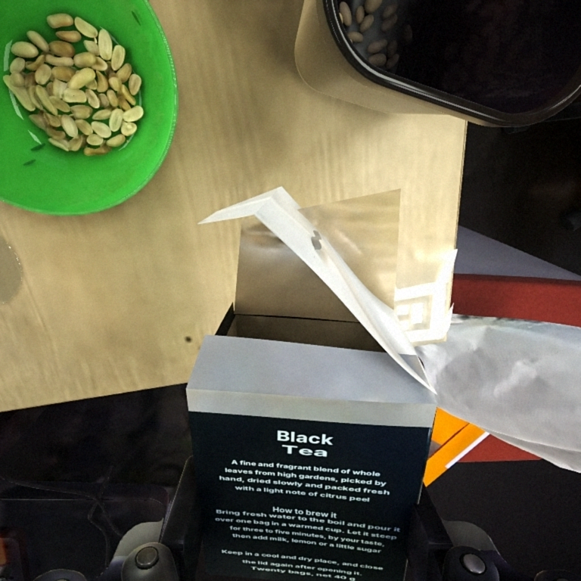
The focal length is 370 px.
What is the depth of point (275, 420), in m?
0.10
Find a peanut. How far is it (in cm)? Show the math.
Location: (87, 129)
Edge pixels: (89, 155), (92, 121)
Size in the image = √((92 - 89)² + (155 - 121)²) = 34 px
Actual size ≈ 2.5 cm
Depth = focal length × actual size / size in the image = 370 × 2.5 / 34 = 27.2 cm
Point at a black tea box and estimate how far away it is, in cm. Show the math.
Location: (293, 391)
Edge pixels: (187, 383), (431, 383)
Size in the image = 431 - 187 = 244 px
Actual size ≈ 6.7 cm
Depth = focal length × actual size / size in the image = 370 × 6.7 / 244 = 10.2 cm
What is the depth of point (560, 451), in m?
0.47
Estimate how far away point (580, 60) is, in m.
0.17
